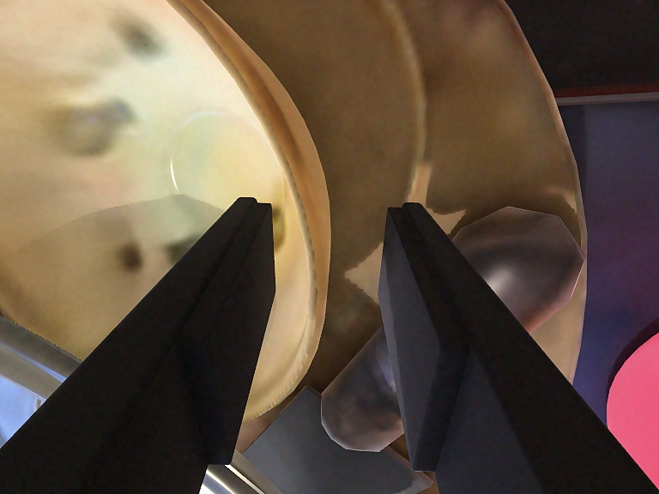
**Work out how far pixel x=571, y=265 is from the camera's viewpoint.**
83mm

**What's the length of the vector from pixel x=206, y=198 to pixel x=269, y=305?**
74mm

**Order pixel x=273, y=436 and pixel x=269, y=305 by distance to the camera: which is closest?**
Pixel x=269, y=305

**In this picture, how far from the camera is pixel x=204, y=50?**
86mm

